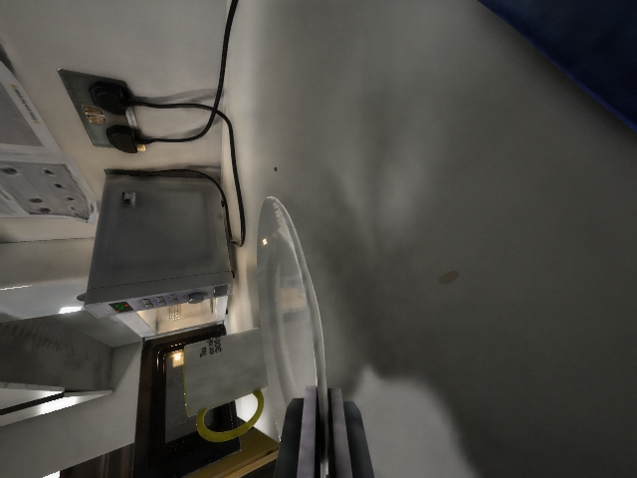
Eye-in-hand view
In terms of depth, which comes first from the camera: the white mug at pixel <211, 379> or the black power cable at pixel <243, 240>? the white mug
please estimate depth for the black plug at pixel <112, 101>
I need it in centimetres. 39.7 centimetres
From where the camera is, is pixel <93, 113> the more distant one compared to pixel <349, 432>? yes
